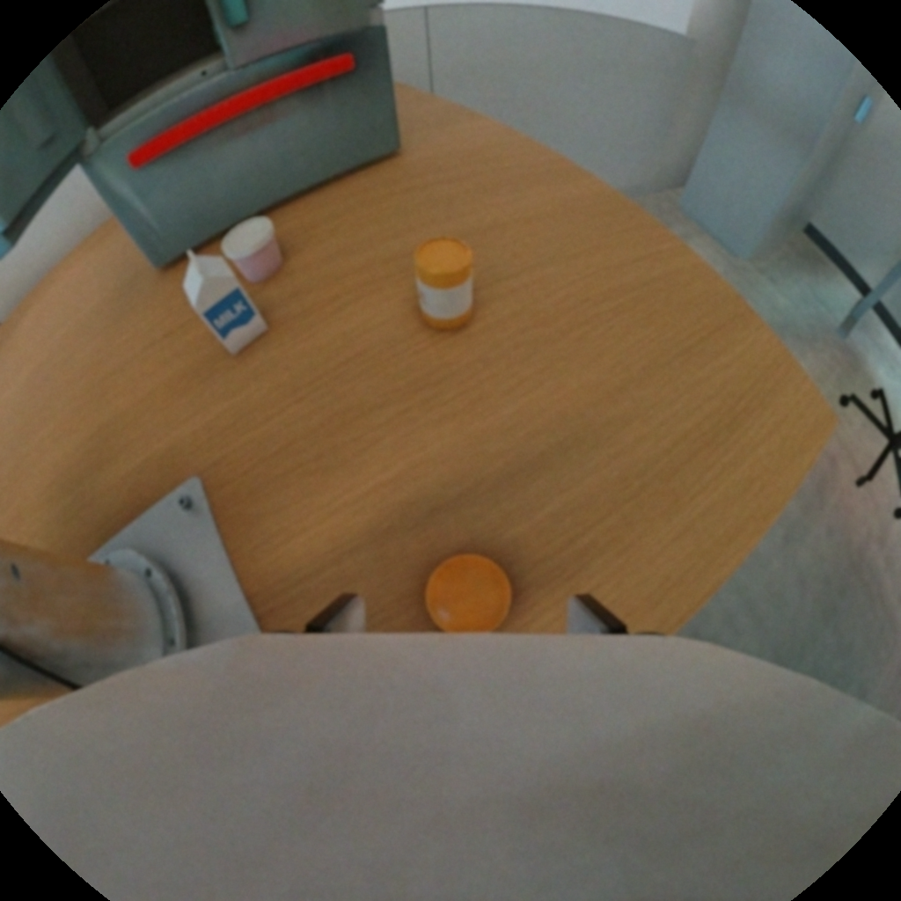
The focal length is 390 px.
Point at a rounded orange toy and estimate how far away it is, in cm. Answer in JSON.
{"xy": [473, 603], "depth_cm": 19.5}
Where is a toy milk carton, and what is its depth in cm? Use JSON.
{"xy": [204, 274], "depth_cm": 23.8}
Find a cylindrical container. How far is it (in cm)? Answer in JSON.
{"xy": [435, 294], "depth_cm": 27.2}
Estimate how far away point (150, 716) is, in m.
0.03
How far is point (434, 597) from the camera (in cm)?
20.4
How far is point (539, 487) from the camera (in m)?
0.26
